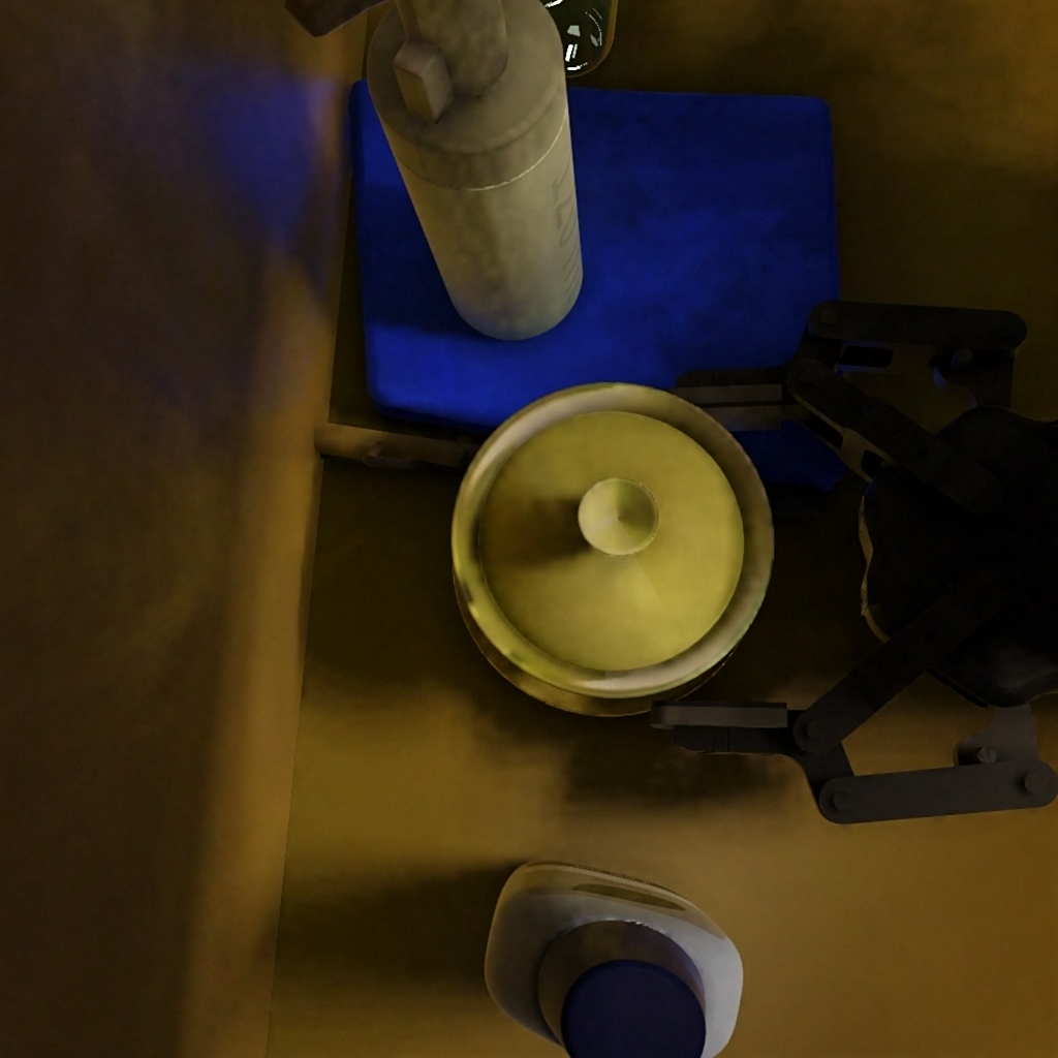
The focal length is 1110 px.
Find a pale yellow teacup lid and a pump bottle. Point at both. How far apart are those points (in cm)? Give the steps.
Pale yellow teacup lid: pixel (562, 563), depth ≈ 29.9 cm
Pump bottle: pixel (502, 266), depth ≈ 31.5 cm
Gap across the image ≈ 8.5 cm
Depth gap = 31.5 - 29.9 = 1.6 cm
Distance = √(gap across the image² + depth gap²) = √(8.5² + 1.6²) = 8.6 cm
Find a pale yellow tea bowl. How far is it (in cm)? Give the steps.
Pixel: (534, 661)
Edges: (451, 540), (773, 540)
Span in the image = 773 - 451 = 322 px
True span ≈ 9.0 cm
Distance = focal length · true span / span in the image = 1110 · 9.0 / 322 = 31.0 cm
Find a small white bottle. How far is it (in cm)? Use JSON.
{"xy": [557, 905], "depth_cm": 25.7}
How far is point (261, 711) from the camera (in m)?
0.312
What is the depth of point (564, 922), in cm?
24.9
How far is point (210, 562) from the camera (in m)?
0.257
